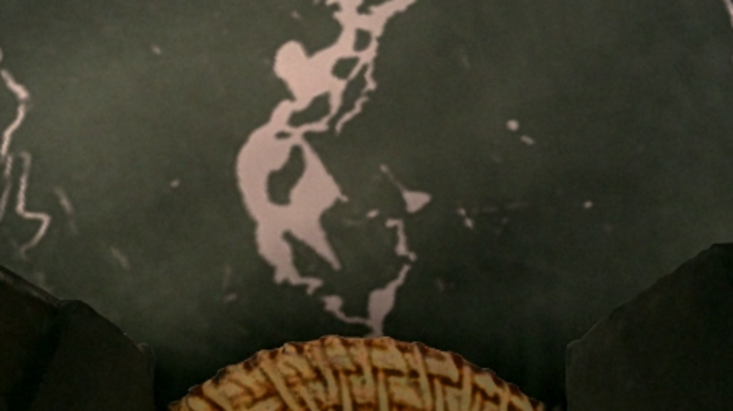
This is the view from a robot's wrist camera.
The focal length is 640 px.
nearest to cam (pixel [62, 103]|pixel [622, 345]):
Pixel [622, 345].
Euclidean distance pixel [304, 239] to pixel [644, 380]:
2 in.
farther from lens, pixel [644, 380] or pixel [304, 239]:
Pixel [304, 239].
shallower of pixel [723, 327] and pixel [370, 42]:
Pixel [723, 327].
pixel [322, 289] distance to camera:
4 in.
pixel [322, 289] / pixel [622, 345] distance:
2 in.
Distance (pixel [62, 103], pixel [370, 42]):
2 in.
